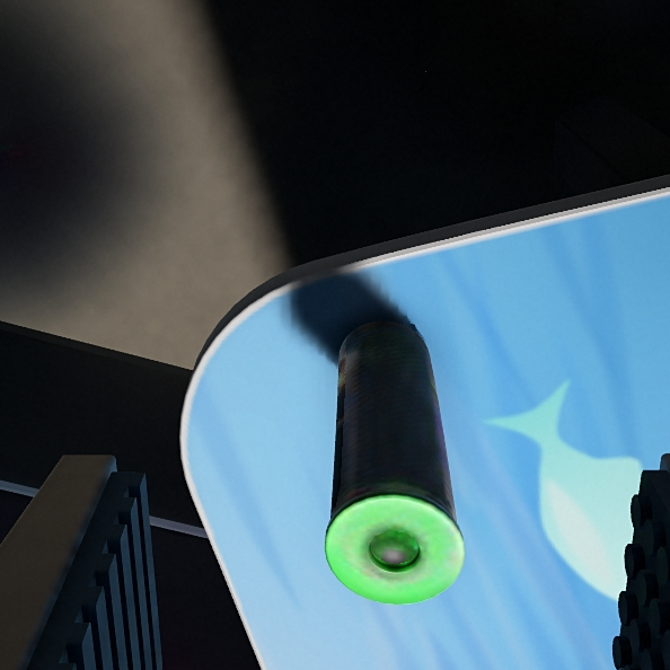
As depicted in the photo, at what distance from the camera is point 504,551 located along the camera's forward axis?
0.228 meters

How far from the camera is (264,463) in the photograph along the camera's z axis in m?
0.220

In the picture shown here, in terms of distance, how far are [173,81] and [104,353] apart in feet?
0.707

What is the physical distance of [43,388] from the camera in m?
0.680

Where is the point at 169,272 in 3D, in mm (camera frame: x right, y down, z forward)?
(-127, -48, 781)

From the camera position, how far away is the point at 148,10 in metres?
0.710

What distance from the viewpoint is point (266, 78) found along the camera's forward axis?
72.6 cm

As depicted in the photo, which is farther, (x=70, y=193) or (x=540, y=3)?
(x=70, y=193)

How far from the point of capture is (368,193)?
2.482ft

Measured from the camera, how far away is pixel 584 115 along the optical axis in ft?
2.307

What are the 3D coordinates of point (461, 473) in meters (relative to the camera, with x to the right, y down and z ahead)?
(0.028, 0.030, 0.220)

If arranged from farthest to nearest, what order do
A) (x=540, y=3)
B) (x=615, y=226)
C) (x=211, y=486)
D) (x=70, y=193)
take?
(x=70, y=193), (x=540, y=3), (x=211, y=486), (x=615, y=226)

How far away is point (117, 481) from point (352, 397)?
0.091m

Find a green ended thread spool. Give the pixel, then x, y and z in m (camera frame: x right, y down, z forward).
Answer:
[388, 535], at (0.008, 0.029, 0.147)

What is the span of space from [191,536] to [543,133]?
388mm

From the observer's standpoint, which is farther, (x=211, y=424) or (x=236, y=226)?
(x=236, y=226)

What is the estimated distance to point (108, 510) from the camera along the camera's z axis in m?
0.084

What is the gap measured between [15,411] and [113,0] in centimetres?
29.1
